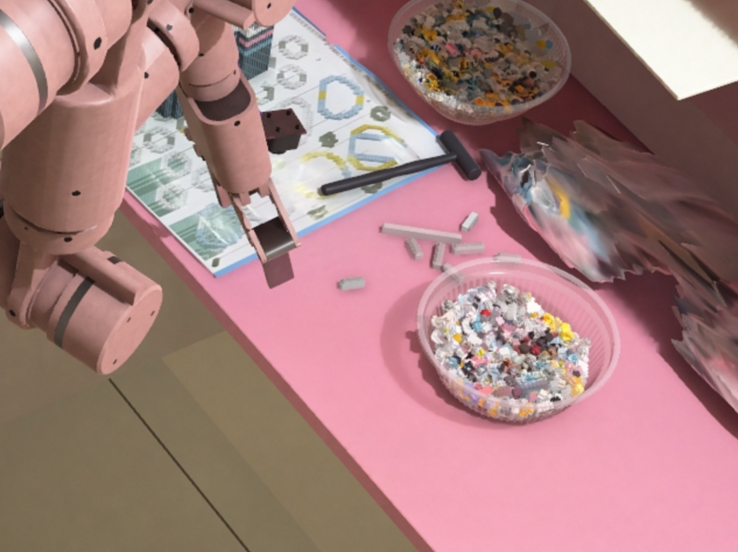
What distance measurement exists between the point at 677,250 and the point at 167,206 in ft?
1.357

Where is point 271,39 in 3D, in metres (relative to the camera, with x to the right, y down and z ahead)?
(-0.083, -0.201, 2.316)

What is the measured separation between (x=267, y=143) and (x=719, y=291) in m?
0.412

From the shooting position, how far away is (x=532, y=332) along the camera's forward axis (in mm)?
2133

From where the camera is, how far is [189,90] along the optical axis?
1.905 m

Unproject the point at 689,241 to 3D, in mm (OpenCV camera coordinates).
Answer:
(260, -28, 2213)

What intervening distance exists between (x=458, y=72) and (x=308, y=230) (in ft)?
0.679

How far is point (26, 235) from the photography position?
1591mm

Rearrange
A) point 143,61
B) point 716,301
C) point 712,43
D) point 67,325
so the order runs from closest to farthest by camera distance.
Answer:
point 143,61
point 67,325
point 712,43
point 716,301

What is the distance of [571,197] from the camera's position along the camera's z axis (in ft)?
7.213

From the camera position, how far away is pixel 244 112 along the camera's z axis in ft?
6.222

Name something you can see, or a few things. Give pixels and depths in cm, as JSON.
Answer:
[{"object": "small black hammer", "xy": [468, 165], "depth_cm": 227.7}]

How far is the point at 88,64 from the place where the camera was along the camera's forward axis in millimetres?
1382

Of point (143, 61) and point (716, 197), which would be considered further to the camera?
point (716, 197)

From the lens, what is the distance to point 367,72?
2357mm

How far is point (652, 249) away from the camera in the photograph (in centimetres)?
219.1

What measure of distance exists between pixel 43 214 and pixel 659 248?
75.7 centimetres

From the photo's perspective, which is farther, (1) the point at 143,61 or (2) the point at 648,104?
(2) the point at 648,104
